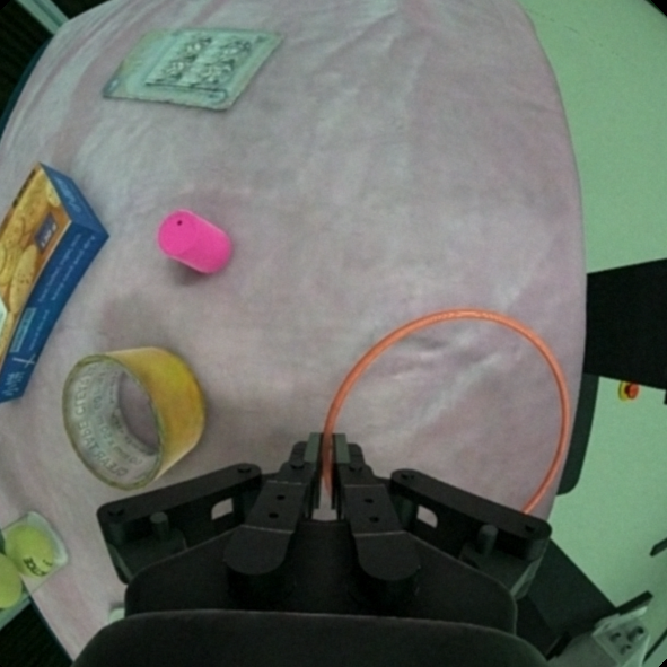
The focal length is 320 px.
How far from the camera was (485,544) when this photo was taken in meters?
0.065

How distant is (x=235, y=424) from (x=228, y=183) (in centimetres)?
17.1

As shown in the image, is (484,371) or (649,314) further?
(649,314)

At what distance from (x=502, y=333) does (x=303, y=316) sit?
0.456 ft

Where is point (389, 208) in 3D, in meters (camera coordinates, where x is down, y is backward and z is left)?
(-0.085, -0.203, -0.038)

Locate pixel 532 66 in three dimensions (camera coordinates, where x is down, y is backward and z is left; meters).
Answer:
(-0.267, -0.196, -0.198)

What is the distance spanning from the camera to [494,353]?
20.4cm

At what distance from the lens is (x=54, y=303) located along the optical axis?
0.195m

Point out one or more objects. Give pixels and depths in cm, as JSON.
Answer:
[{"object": "orange ring", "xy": [331, 426], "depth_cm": 14.8}, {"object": "clear cylindrical container", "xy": [47, 549], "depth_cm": 19.1}, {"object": "pink cup", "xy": [175, 236], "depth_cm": 15.9}]

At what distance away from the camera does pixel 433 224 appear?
0.665ft

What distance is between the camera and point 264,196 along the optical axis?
0.204 m

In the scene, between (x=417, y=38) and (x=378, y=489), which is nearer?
(x=378, y=489)

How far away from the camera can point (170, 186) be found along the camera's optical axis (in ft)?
0.671

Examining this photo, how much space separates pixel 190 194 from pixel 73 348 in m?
0.162

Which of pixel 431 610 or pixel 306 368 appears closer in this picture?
pixel 431 610

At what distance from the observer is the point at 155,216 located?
0.205 meters

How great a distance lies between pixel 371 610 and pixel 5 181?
495 millimetres

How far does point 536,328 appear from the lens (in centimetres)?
20.3
